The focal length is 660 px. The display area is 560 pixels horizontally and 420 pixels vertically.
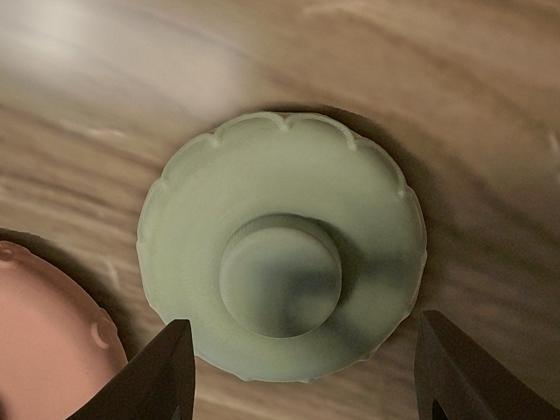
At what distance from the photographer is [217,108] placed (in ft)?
0.500

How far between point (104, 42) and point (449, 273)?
0.099 meters

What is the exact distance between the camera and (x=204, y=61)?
5.86 inches

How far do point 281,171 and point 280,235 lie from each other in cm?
1.4

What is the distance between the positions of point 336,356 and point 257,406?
37 mm

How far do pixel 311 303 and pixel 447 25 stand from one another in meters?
0.068

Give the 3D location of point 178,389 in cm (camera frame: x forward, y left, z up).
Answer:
(10.1, 1.6, -2.8)

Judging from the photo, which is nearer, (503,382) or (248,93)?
(503,382)

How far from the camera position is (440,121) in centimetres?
15.2

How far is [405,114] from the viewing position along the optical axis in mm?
152

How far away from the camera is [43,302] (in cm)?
15.2

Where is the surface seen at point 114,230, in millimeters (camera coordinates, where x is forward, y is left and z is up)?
(162, 41, -5)

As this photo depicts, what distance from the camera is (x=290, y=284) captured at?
137 millimetres

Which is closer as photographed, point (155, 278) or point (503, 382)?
point (503, 382)

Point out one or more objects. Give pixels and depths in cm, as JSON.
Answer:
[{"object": "green disc", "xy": [330, 247], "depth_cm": 13.8}]

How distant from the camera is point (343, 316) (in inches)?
5.88

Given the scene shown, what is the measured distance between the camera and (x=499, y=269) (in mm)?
164
